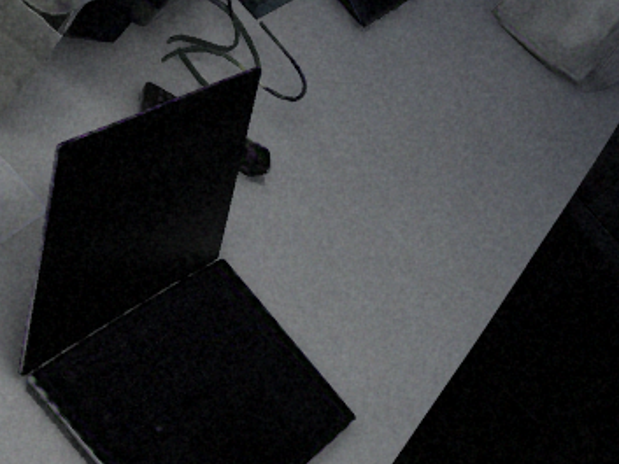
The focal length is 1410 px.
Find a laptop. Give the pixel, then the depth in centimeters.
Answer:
(235, 400), 140.7 centimeters

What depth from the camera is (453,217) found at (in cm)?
196.6

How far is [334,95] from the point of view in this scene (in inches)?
76.98

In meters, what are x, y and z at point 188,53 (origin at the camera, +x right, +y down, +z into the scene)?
(-0.151, -0.221, 1.776)

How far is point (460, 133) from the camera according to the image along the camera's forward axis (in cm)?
213.9

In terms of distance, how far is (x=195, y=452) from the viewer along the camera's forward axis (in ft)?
4.342

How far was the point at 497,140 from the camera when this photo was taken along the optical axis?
7.247 ft

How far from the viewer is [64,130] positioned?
1517 mm

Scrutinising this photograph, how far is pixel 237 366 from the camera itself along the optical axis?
144.0 cm

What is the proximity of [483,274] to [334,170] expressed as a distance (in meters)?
0.262

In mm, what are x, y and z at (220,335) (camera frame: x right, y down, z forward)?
(-93, 107, 1454)

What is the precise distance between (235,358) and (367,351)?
236mm

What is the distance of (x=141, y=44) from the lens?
5.635ft
